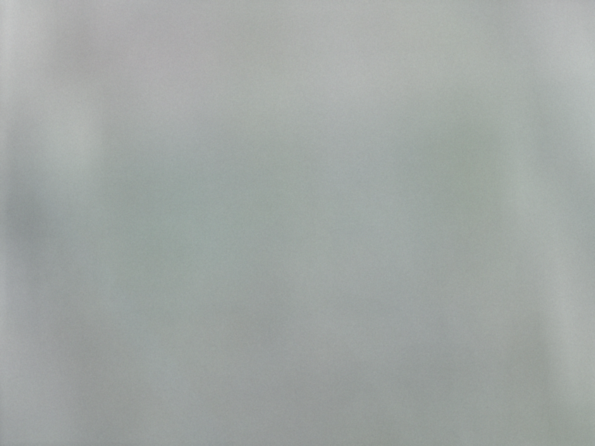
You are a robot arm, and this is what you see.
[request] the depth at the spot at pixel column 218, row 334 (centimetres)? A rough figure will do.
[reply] About 5 cm
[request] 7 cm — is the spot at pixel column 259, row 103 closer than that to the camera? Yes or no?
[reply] Yes
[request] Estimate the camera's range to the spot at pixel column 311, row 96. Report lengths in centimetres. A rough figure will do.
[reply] About 5 cm
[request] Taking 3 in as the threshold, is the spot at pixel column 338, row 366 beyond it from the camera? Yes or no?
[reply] No
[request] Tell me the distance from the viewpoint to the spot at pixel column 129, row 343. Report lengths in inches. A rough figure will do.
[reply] About 2 in
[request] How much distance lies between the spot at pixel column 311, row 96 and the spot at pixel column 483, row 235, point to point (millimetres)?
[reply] About 24 mm
